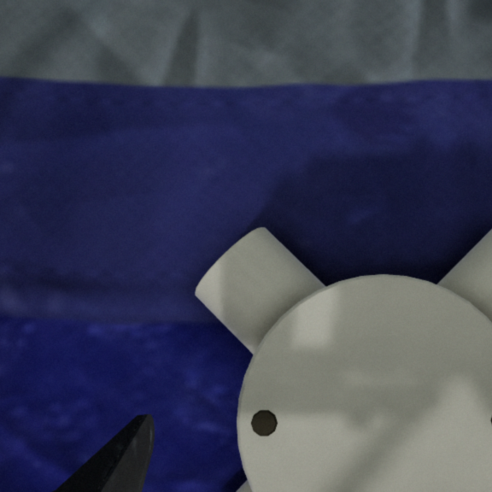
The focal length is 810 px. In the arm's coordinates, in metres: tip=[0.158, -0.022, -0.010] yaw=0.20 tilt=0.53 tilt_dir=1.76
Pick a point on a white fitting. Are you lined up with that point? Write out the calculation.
White fitting: at (321, 410)
Where the gripper would land: (381, 393)
Gap right in the picture ≈ -0.014 m
Gap up in the picture ≈ -0.003 m
Picture right, in the arm's axes = (cos(yaw), sin(yaw)) = (cos(0.20), sin(0.20)) = (0.980, 0.199)
Picture up, in the arm's axes = (-sin(yaw), cos(yaw)) = (-0.199, 0.980)
Move = gap right × picture right + gap up × picture up = -0.014 × (0.980, 0.199) + (-0.003) × (-0.199, 0.980) = (-0.013, -0.006) m
New position = tip + move = (0.158, -0.022) + (-0.013, -0.006) = (0.145, -0.028) m
Distance to move = √((-0.013)² + (-0.006)²) = 0.014 m
Lined up (within 0.02 m)? 0.014 < 0.02, so yes
